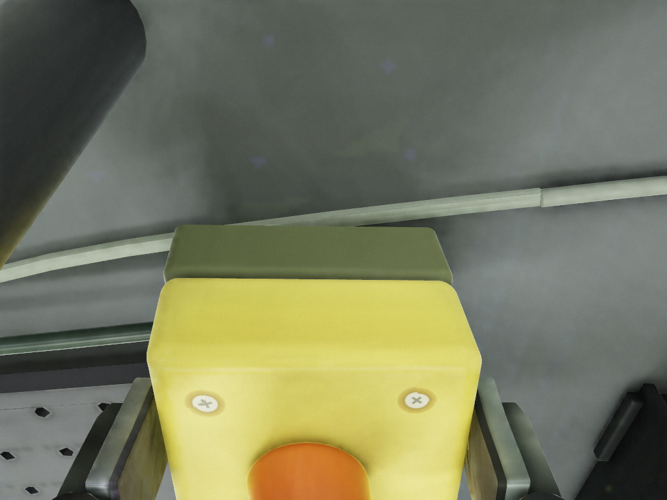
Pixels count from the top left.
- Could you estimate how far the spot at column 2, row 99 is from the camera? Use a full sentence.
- The depth of the spot at column 2, row 99 is 99 mm.
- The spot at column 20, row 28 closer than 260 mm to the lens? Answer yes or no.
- yes
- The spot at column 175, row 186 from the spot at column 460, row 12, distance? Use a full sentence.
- A string stretched from the spot at column 175, row 186 to the spot at column 460, row 12 would measure 97 mm.
